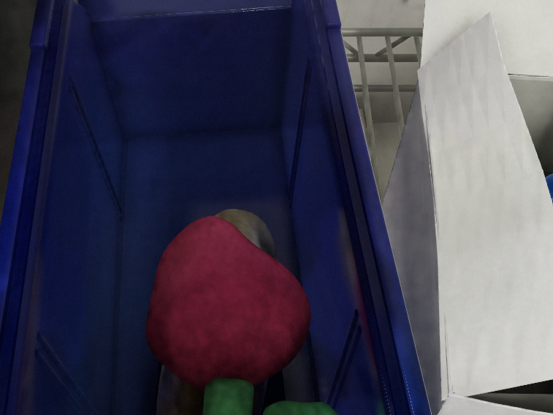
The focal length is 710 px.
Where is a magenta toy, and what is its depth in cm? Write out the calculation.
Position in the image: (237, 322)
Edges: (156, 272), (278, 371)
Apparent size = √((278 − 156)² + (371 − 272)²) = 157 px
True size ≈ 5.9 cm
Distance = focal length × true size ÷ apparent size = 710 × 5.9 ÷ 157 = 26.7 cm
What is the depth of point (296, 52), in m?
0.365
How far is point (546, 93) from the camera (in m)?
0.289
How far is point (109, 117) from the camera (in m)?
0.400
